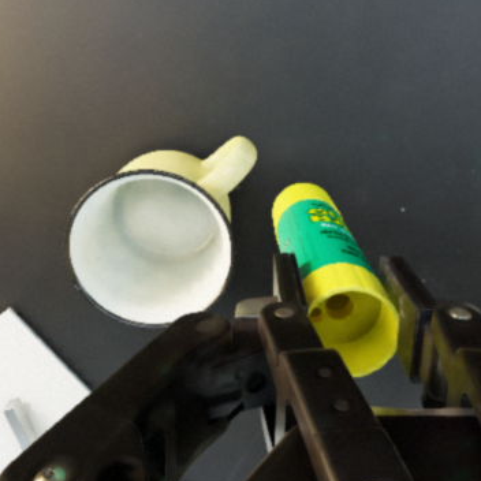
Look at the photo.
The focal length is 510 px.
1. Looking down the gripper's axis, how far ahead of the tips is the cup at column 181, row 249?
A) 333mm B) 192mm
B)
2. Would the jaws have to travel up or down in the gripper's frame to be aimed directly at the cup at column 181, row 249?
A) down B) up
A)
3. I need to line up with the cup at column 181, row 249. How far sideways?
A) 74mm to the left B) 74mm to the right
A)
